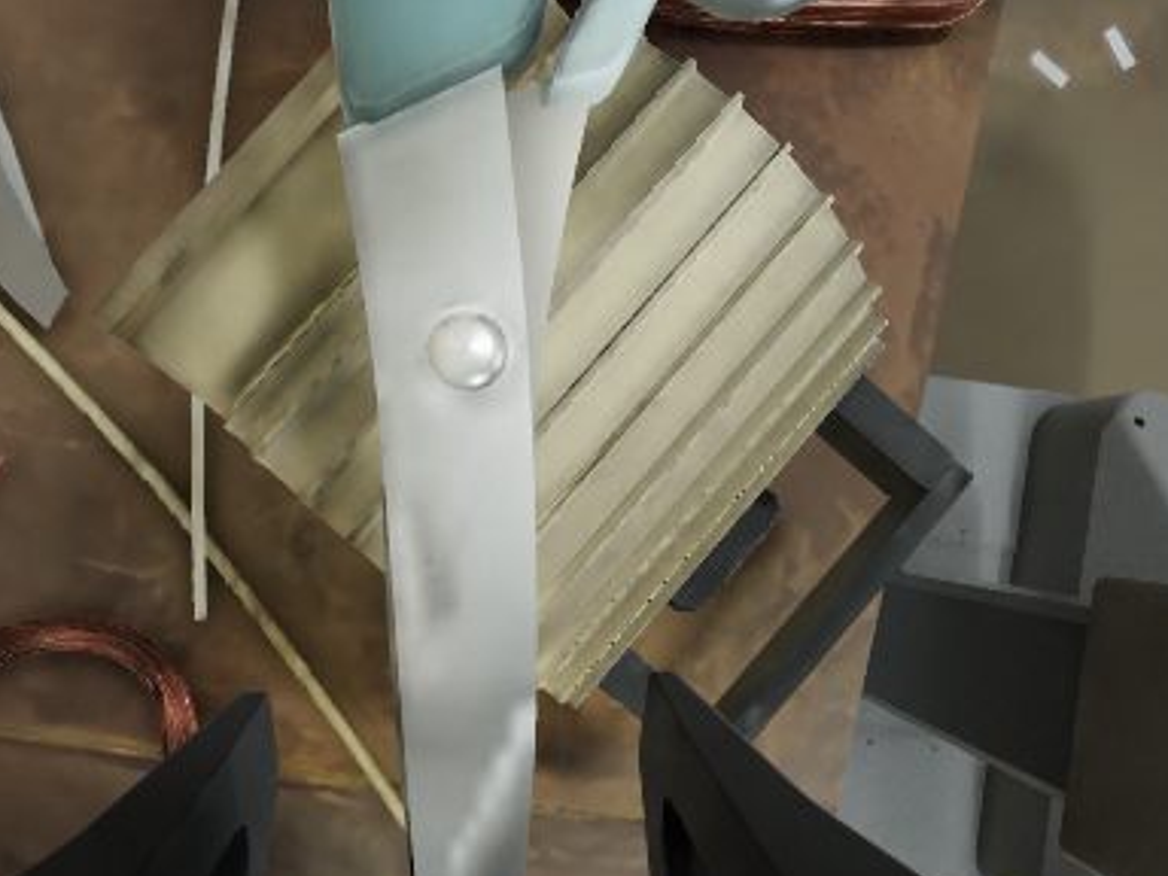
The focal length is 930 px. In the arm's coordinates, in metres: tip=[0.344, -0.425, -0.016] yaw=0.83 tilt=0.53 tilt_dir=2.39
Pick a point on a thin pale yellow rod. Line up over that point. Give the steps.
Thin pale yellow rod: pixel (77, 396)
Spot straight below the gripper: (462, 706)
Gap right in the image ~ -0.115 m
Gap up in the image ~ 0.053 m
Image right, in the arm's axes = (cos(yaw), sin(yaw)) = (cos(0.83), sin(0.83)) = (0.675, 0.738)
Image up, in the arm's axes = (-sin(yaw), cos(yaw)) = (-0.738, 0.675)
Move = gap right * image right + gap up * image up = -0.115 * (0.675, 0.738) + 0.053 * (-0.738, 0.675) = (-0.117, -0.049) m
Target = tip + move = (0.344, -0.425) + (-0.117, -0.049) = (0.227, -0.474) m
Distance to move = sqrt((-0.117)**2 + (-0.049)**2) = 0.127 m
Already lined up (within 0.02 m)? 0.127 >= 0.02, so no
